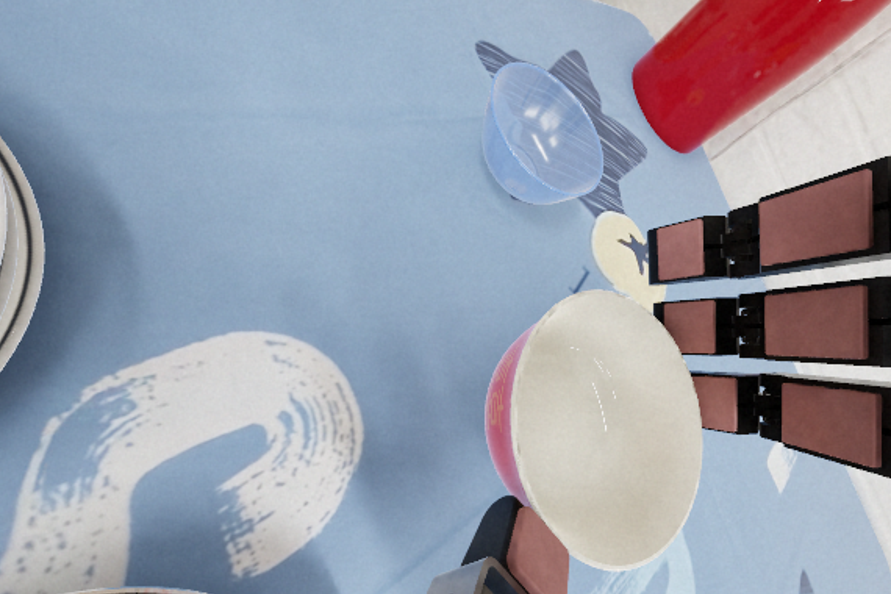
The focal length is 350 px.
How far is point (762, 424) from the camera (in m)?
0.152
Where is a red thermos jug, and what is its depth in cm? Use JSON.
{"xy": [737, 28], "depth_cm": 31.8}
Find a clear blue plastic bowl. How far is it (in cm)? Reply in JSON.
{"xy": [516, 143], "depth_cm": 27.3}
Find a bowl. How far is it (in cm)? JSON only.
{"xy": [560, 404], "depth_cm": 18.1}
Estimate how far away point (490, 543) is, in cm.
9.9
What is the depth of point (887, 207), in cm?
10.6
